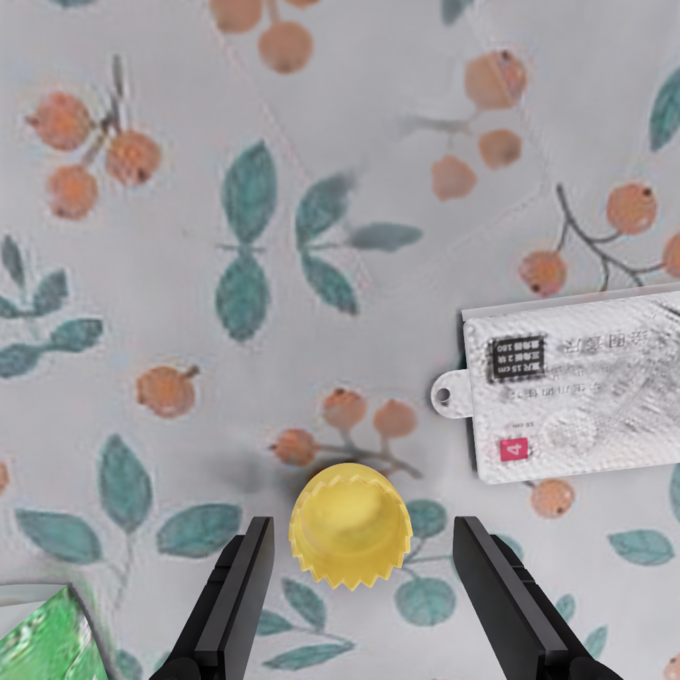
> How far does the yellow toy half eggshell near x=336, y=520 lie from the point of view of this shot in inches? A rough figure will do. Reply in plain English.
Approximately 4 in.
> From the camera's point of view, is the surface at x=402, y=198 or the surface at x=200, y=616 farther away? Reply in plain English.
Looks like the surface at x=402, y=198.
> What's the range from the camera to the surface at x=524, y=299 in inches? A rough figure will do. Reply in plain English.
4 in or so.
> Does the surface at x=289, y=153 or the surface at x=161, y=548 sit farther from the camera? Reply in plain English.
The surface at x=161, y=548 is the more distant one.
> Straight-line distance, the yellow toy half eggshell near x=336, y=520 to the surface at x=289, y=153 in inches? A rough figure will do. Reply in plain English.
Straight line: 6 in.
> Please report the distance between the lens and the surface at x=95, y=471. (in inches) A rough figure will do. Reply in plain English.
The camera is 4 in from the surface at x=95, y=471.
